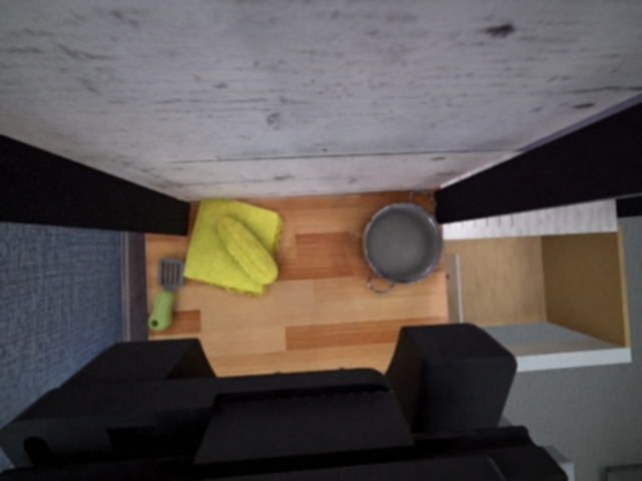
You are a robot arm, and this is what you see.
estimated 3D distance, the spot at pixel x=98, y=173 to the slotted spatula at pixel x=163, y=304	6.4 inches
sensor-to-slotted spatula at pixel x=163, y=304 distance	9.8 inches
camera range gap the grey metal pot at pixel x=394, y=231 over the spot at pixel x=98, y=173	5.2 inches
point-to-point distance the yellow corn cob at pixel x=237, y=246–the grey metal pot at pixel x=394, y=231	8.0 inches
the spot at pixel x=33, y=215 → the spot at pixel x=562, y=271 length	26.8 inches
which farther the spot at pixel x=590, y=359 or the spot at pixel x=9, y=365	the spot at pixel x=590, y=359
